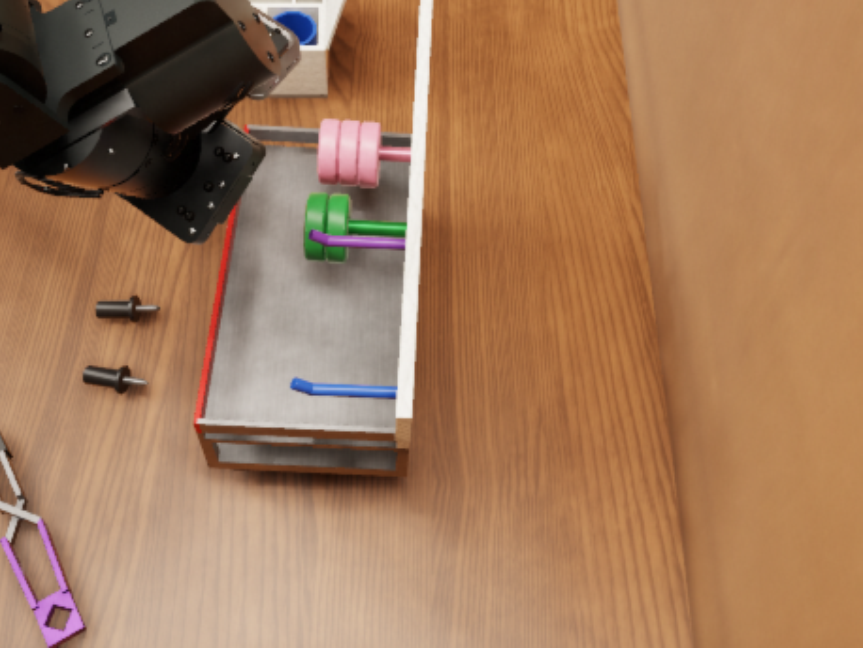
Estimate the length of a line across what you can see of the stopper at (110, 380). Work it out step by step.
Real size ≈ 4.7 cm
Endpoints: (82, 380), (146, 380)
Size in pixels = 146 - 82 = 64 px
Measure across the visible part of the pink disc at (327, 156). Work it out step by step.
Real size ≈ 4.6 cm
Endpoints: (327, 184), (329, 118)
Size in pixels = sqrt((329 - 327)^2 + (184 - 118)^2) = 66 px
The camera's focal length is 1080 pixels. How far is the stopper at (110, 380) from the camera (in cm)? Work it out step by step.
Depth = focal length * real size / size in pixels = 1080 * 4.7 / 64 = 79.3 cm
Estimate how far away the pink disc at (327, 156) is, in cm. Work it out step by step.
Depth = focal length * real size / size in pixels = 1080 * 4.6 / 66 = 75.3 cm
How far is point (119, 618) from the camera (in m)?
0.707
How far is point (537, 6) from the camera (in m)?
1.046
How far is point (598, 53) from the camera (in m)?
1.015
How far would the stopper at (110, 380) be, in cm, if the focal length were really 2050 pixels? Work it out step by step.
Depth = focal length * real size / size in pixels = 2050 * 4.7 / 64 = 150.5 cm
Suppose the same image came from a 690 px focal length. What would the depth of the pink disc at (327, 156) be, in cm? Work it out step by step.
Depth = focal length * real size / size in pixels = 690 * 4.6 / 66 = 48.1 cm
